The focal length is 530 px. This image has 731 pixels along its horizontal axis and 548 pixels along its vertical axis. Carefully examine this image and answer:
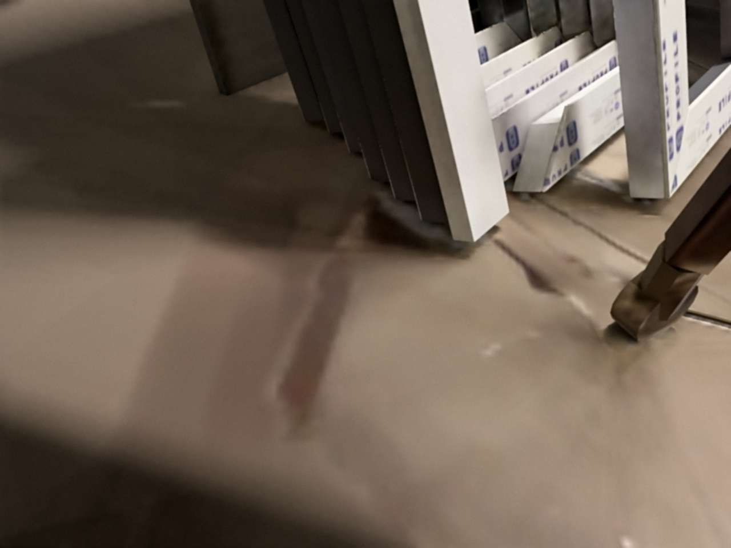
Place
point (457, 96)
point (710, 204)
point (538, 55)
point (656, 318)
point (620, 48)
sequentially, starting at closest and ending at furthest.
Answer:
1. point (710, 204)
2. point (656, 318)
3. point (457, 96)
4. point (620, 48)
5. point (538, 55)

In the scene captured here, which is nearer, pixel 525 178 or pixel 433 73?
pixel 433 73

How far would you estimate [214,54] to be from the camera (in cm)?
81.2

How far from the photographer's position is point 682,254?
395 mm

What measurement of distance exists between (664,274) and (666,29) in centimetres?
28.9

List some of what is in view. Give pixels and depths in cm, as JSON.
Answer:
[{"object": "brown stand", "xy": [706, 222], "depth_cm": 37.0}]

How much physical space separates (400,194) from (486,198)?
0.379 feet

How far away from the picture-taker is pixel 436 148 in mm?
525

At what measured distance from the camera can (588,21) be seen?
0.831 meters

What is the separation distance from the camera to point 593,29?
0.832 m

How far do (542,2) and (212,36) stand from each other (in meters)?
0.522

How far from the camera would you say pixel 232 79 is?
84.5 centimetres

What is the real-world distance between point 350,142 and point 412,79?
20.1 cm

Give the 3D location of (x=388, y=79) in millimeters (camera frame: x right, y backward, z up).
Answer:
(23, -538, 197)

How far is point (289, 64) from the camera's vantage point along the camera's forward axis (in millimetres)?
734

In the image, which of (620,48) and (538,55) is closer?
(620,48)

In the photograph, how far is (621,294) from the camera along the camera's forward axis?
1.532 feet

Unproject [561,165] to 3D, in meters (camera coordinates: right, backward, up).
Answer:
(0.234, -0.637, 0.129)
